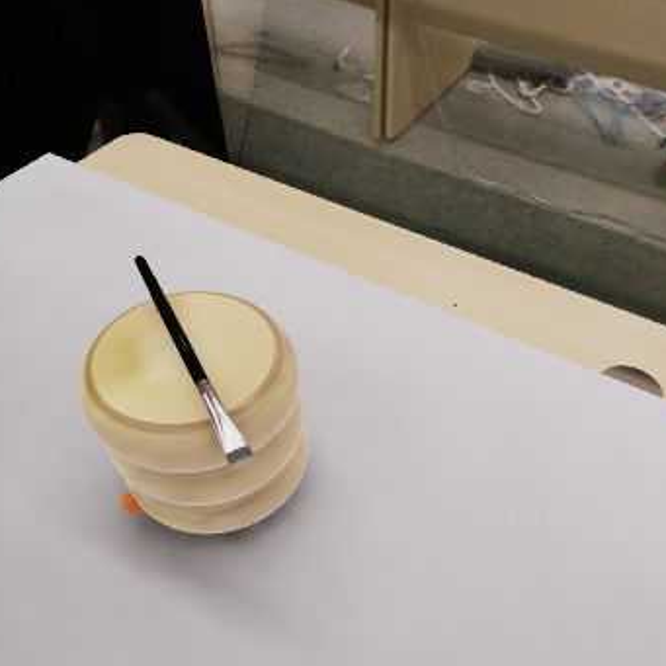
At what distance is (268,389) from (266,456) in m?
0.039

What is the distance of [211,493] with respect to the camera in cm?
30.3

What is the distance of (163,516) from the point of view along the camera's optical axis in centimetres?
32.8

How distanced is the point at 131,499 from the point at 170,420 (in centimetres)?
8.8

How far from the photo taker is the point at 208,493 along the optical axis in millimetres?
303

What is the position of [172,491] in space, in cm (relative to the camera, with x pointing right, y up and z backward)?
(-7.8, -8.0, -30.3)

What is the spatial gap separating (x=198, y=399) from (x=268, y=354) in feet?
0.132

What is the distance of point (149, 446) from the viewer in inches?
10.95

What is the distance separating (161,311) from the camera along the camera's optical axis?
0.322 m

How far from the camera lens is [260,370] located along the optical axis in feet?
0.979

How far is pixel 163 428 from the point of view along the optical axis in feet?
0.908

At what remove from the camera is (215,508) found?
12.66 inches

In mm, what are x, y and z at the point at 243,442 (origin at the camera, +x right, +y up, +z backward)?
(-38, -49, -265)

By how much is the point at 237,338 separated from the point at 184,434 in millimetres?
58
